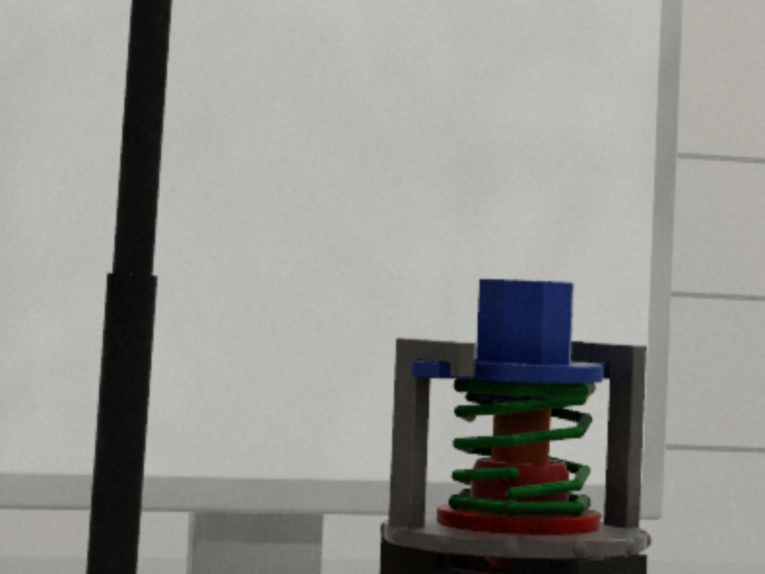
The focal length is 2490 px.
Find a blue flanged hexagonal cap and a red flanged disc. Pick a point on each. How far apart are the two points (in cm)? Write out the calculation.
Blue flanged hexagonal cap: pixel (513, 320), depth: about 59.5 cm
Red flanged disc: pixel (470, 520), depth: about 59.0 cm
Offset in the image plane: about 4.8 cm
Depth offset = 59.5 - 59.0 = 0.5 cm
Distance = sqrt(offset in the image plane^2 + depth offset^2) = sqrt(4.8^2 + 0.5^2) = 4.8 cm
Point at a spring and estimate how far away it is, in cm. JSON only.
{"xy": [573, 396], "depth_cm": 59.5}
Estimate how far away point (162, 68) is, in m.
1.159
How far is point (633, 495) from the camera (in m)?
0.613
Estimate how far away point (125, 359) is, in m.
1.152
